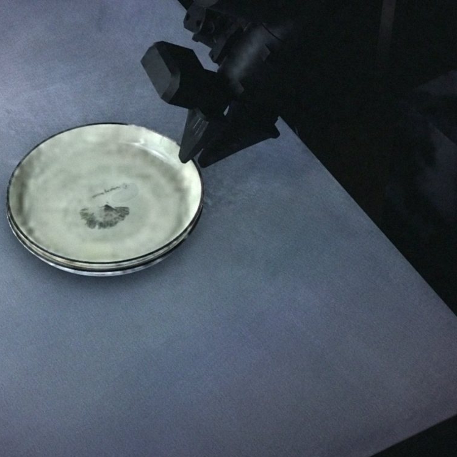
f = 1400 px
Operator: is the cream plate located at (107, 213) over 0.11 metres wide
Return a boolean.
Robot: true
